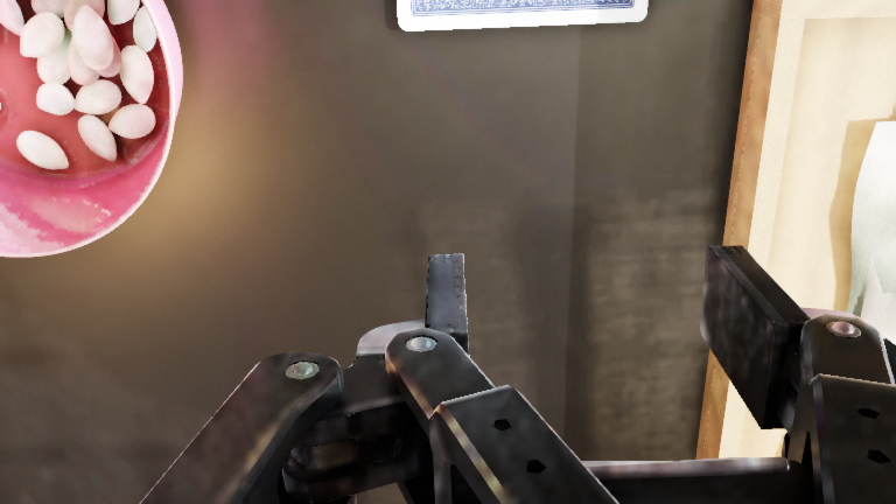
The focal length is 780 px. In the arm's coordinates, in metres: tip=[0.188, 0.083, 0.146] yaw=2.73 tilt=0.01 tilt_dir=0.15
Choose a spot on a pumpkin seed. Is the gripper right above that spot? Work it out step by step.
Pumpkin seed: pixel (70, 4)
Spot straight below the gripper: (525, 135)
Offset right in the image ~ -0.156 m
Offset up in the image ~ 0.054 m
Image right, in the arm's axes = (cos(yaw), sin(yaw)) = (cos(2.73), sin(2.73)) = (-0.916, 0.400)
Image up, in the arm's axes = (-sin(yaw), cos(yaw)) = (-0.400, -0.916)
Move = offset right * image right + offset up * image up = -0.156 * (-0.916, 0.400) + 0.054 * (-0.400, -0.916) = (0.121, -0.112) m
Target = tip + move = (0.188, 0.083) + (0.121, -0.112) = (0.309, -0.029) m
Distance to move = sqrt(0.121**2 + (-0.112)**2) = 0.165 m
Lined up (within 0.02 m)? 0.165 >= 0.02, so no
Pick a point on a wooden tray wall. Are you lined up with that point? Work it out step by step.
Wooden tray wall: pixel (776, 76)
Spot straight below the gripper: (525, 135)
Offset right in the image ~ 0.081 m
Offset up in the image ~ 0.024 m
Image right, in the arm's axes = (cos(yaw), sin(yaw)) = (cos(2.73), sin(2.73)) = (-0.916, 0.400)
Image up, in the arm's axes = (-sin(yaw), cos(yaw)) = (-0.400, -0.916)
Move = offset right * image right + offset up * image up = 0.081 * (-0.916, 0.400) + 0.024 * (-0.400, -0.916) = (-0.084, 0.010) m
Target = tip + move = (0.188, 0.083) + (-0.084, 0.010) = (0.104, 0.093) m
Distance to move = sqrt((-0.084)**2 + 0.010**2) = 0.085 m
Lined up (within 0.02 m)? 0.085 >= 0.02, so no
